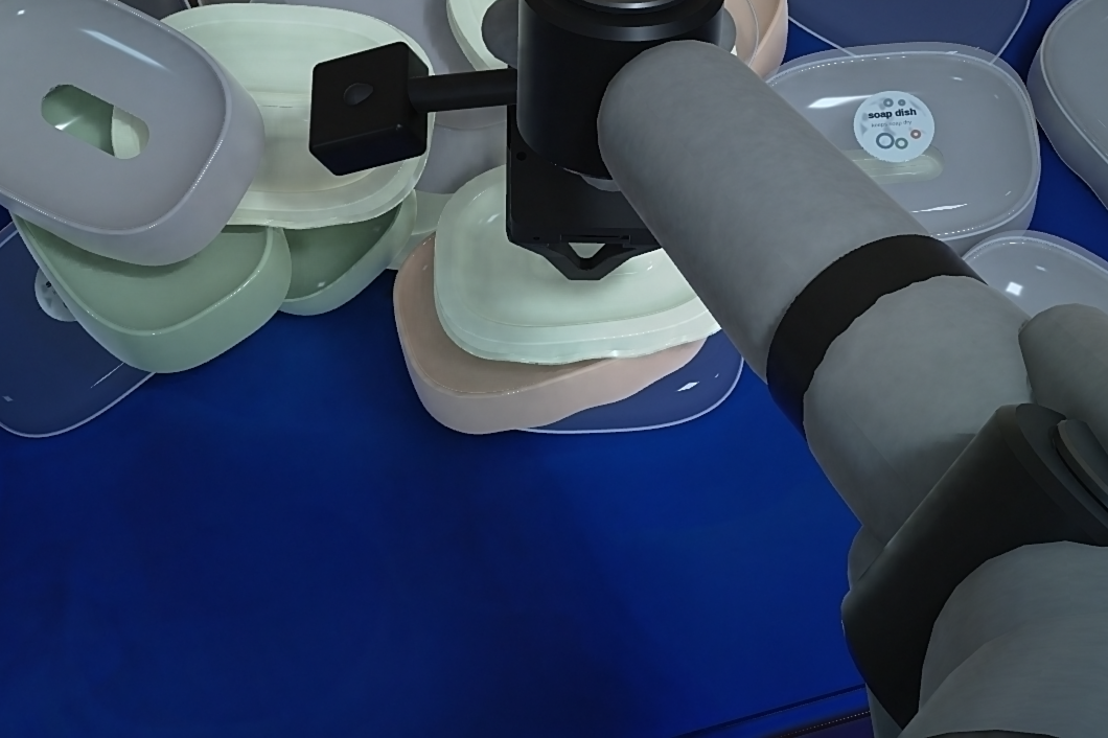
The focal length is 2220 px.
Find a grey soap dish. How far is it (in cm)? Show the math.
Pixel: (89, 32)
Edge pixels: (50, 231), (156, 19)
Apparent size = √((156 - 50)² + (231 - 19)²) = 237 px
Physical size ≈ 9.9 cm
Depth = focal length × physical size / apparent size = 2220 × 9.9 / 237 = 92.7 cm
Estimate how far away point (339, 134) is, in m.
0.843
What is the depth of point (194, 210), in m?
0.906
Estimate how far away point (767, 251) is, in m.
0.596
